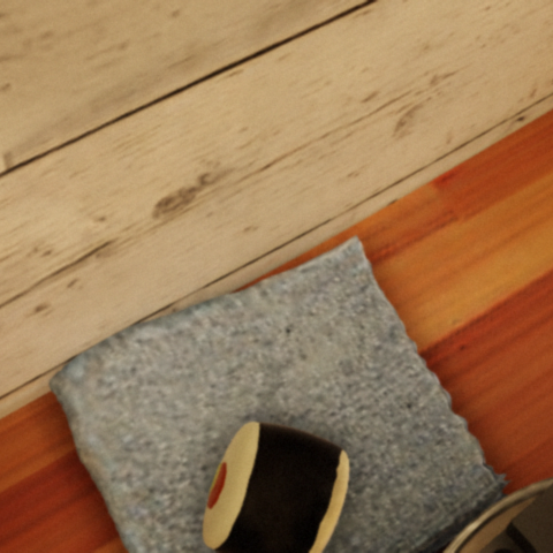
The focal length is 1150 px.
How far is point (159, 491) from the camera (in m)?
0.316
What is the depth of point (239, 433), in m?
0.302
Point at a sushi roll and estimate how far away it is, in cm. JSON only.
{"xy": [256, 495], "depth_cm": 28.8}
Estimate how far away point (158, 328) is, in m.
0.334
